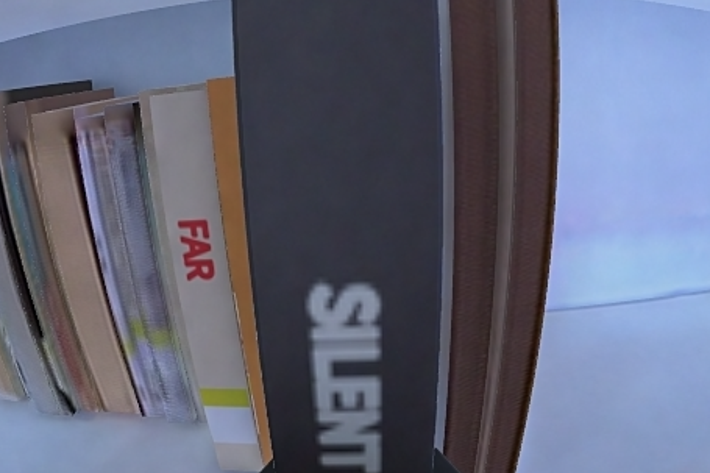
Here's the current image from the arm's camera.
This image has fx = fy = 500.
the cream book @ (x=213, y=347) left-right offset from the jaws (centimeters; positive means right):
-6.9
measured fingertip distance to the shelf book @ (x=144, y=220) (centimeters):
20.1
fingertip plane to the cream book @ (x=213, y=347) (centimeters):
12.5
